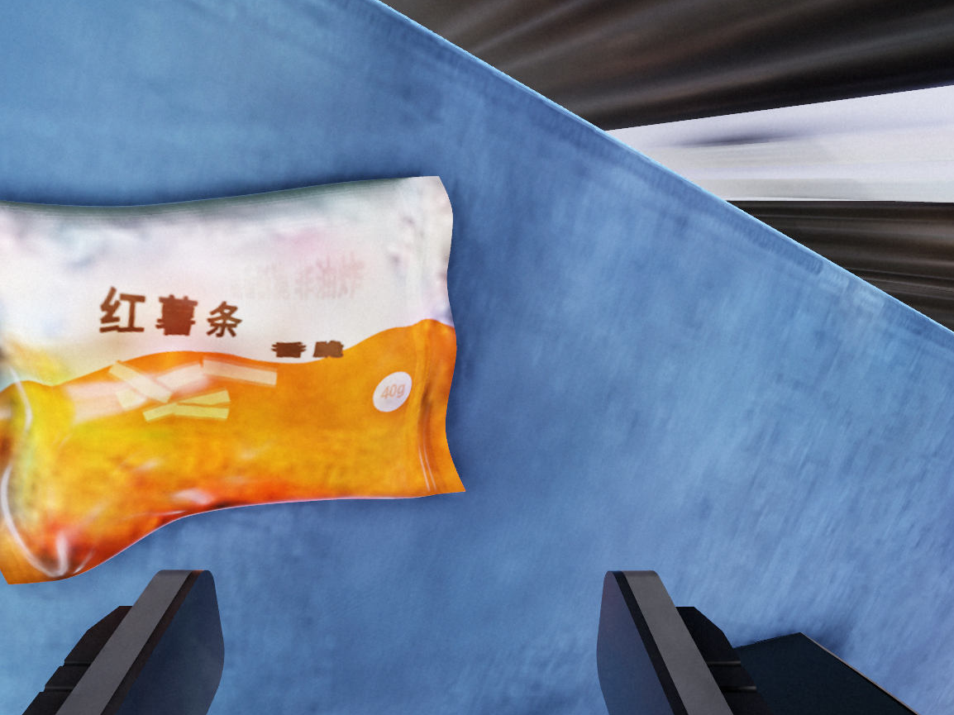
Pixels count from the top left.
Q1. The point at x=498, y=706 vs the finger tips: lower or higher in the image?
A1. lower

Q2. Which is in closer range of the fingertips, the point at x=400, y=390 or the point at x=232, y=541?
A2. point at x=400, y=390

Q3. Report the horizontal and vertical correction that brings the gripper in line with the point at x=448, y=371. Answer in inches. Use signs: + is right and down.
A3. (+0.3, -0.3)

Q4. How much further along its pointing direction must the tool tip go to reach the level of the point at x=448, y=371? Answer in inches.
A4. 3.9

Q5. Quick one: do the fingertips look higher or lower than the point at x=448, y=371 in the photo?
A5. lower

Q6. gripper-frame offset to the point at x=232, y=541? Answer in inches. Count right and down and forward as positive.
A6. (-2.4, +1.7, +3.3)

